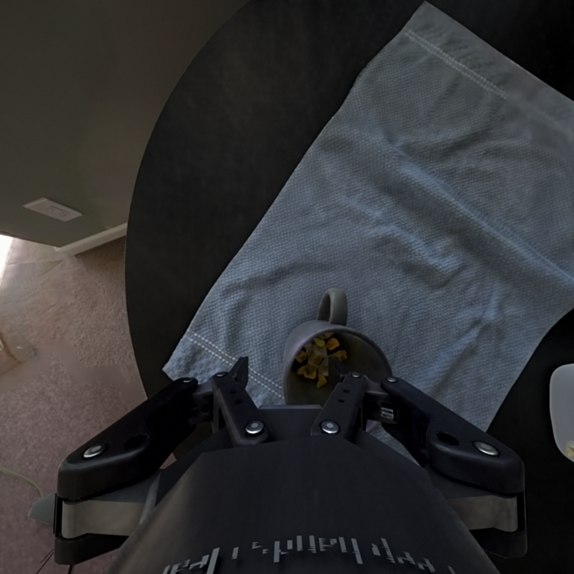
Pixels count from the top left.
Between the spot at (81, 294) and the sweet at (316, 358), the one closer to the camera is the sweet at (316, 358).
Comparing the spot at (99, 317) with the spot at (236, 239), the nearer to the camera is the spot at (236, 239).
The spot at (176, 254) is at a depth of 25.7 cm.
